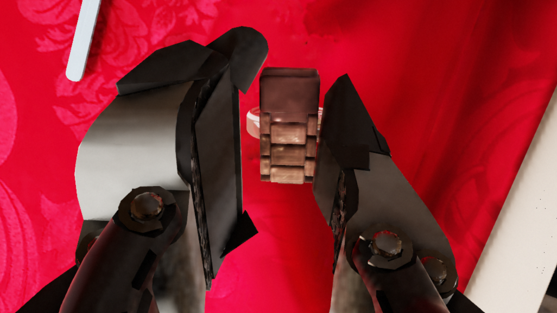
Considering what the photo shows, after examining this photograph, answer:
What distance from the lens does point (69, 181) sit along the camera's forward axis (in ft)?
0.99

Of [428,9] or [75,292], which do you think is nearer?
[75,292]

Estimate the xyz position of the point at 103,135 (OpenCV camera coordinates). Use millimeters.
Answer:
(-29, -3, 85)

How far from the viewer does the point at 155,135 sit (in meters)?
0.09

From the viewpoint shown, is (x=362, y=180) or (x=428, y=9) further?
(x=428, y=9)

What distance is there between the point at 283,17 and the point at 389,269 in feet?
0.74

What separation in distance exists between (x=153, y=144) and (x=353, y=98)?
0.05 metres

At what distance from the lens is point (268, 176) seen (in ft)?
0.47

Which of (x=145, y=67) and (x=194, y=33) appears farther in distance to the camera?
(x=194, y=33)

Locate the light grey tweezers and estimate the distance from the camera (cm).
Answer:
(82, 50), 28.6 cm

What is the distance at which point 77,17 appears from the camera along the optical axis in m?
0.29

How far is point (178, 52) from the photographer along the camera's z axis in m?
0.09

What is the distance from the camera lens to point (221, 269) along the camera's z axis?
30.8 centimetres

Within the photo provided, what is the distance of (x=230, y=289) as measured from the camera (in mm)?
310

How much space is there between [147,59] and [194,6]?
0.688 ft

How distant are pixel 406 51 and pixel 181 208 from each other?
0.758 ft

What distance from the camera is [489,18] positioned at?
0.28m

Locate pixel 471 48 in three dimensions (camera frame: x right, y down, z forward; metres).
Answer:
(0.108, -0.061, 0.288)
